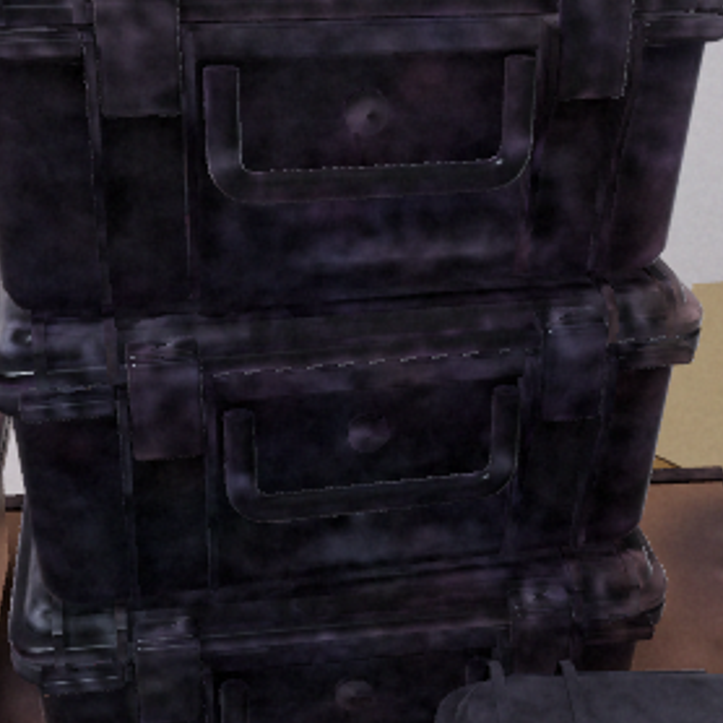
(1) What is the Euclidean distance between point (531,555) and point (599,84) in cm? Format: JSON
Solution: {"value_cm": 21.1}
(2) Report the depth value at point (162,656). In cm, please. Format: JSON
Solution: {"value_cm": 54.3}
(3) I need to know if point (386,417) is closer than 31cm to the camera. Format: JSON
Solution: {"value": false}
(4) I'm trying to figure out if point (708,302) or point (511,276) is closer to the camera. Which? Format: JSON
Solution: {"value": "point (511,276)"}
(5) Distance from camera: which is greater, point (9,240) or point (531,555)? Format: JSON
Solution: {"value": "point (531,555)"}
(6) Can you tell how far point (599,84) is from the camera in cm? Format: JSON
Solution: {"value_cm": 47.2}
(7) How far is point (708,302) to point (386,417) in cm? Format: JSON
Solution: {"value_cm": 85.9}
